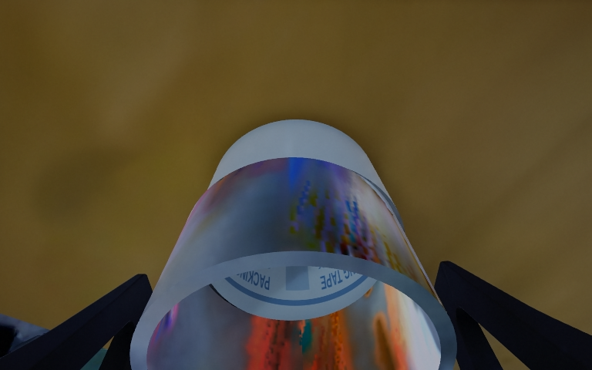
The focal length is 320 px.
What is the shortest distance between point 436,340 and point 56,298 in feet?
0.716

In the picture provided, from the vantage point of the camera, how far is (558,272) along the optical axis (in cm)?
19.6

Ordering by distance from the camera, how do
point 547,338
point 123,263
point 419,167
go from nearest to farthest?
1. point 547,338
2. point 419,167
3. point 123,263

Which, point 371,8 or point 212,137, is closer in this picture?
point 371,8

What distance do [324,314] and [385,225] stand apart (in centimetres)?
7.8

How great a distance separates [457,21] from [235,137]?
0.105m

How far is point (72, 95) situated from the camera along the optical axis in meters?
0.138

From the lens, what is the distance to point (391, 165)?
15.8cm

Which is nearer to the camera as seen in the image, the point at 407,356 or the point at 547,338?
the point at 547,338

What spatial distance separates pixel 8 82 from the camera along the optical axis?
13.5cm

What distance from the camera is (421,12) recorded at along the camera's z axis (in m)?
0.126

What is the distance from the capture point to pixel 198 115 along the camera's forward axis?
0.144 m

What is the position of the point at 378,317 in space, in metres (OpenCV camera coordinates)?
(0.032, 0.051, 0.123)

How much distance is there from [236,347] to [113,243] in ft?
0.325

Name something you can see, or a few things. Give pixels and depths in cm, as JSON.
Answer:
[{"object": "shiny grey tape roll", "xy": [407, 304], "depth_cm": 10.6}]

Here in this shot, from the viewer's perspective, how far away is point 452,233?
0.179 metres

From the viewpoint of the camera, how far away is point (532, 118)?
0.148 meters

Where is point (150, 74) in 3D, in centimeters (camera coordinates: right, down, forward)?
(-6.2, -4.7, 13.5)
